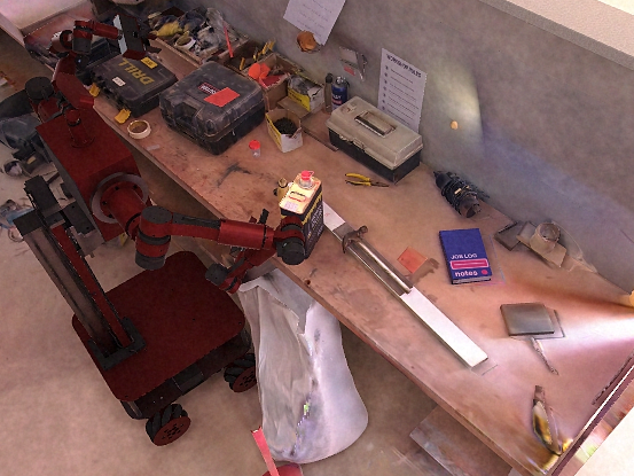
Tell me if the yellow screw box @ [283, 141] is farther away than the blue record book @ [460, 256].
Yes.
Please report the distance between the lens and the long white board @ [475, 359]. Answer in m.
1.88 m.
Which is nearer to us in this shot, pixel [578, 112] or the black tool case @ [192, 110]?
Pixel [578, 112].
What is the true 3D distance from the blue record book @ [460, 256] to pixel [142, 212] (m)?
1.06 m.
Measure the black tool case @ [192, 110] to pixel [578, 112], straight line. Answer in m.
1.45 m.
